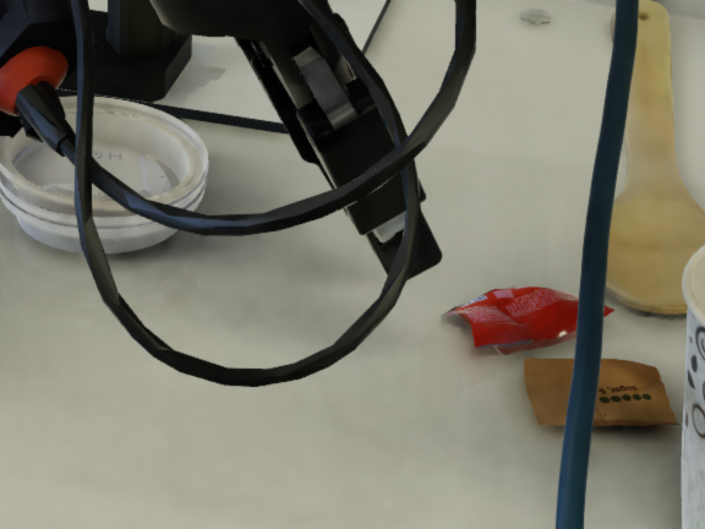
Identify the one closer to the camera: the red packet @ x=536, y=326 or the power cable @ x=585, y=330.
Looks like the power cable.
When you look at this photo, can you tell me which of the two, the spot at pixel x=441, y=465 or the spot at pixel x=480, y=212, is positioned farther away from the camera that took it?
The spot at pixel x=480, y=212 is deeper.
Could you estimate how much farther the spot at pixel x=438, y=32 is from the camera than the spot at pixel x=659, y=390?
Approximately 27.3 centimetres.
